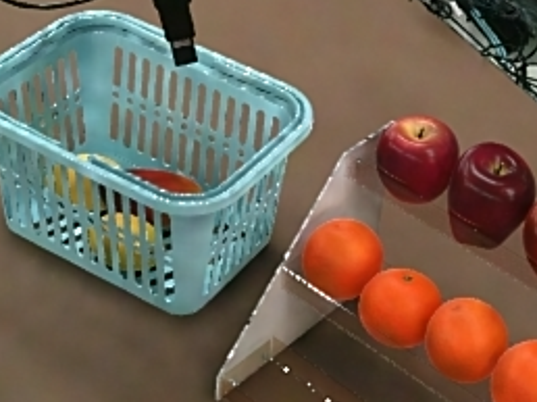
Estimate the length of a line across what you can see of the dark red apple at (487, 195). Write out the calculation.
Real size ≈ 8.1 cm
Edge pixels: (470, 225), (514, 152)
Apparent size = √((514 - 470)² + (225 - 152)²) = 85 px
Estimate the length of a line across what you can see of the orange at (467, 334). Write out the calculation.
Real size ≈ 7.3 cm
Edge pixels: (443, 374), (487, 304)
Apparent size = √((487 - 443)² + (374 - 304)²) = 83 px
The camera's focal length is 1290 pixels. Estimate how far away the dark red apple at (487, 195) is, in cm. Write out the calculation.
Distance from the camera = focal length · real size / apparent size = 1290 · 8.1 / 85 = 122.9 cm
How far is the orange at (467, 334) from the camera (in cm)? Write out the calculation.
Distance from the camera = focal length · real size / apparent size = 1290 · 7.3 / 83 = 113.5 cm
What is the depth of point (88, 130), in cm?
150.5
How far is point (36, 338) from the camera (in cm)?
129.6
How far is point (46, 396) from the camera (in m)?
1.238
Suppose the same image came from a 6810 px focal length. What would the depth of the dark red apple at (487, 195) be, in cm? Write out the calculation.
Distance from the camera = focal length · real size / apparent size = 6810 · 8.1 / 85 = 649.0 cm
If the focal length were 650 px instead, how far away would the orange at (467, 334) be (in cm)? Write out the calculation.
Distance from the camera = focal length · real size / apparent size = 650 · 7.3 / 83 = 57.2 cm
